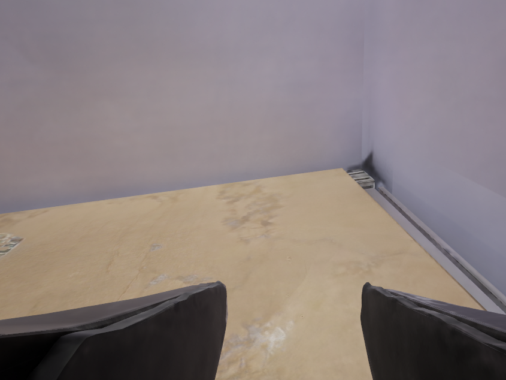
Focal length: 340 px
(1) What lateral correction lines the TCP up with pixel (477, 132)?
Solution: Compared with the fingertips, pixel (477, 132) sits off to the side by 0.23 m right.
(2) Distance the end effector must still advance to draw level with pixel (477, 132)?
Solution: The along-axis distance from the fingertips to pixel (477, 132) works out to 0.31 m.
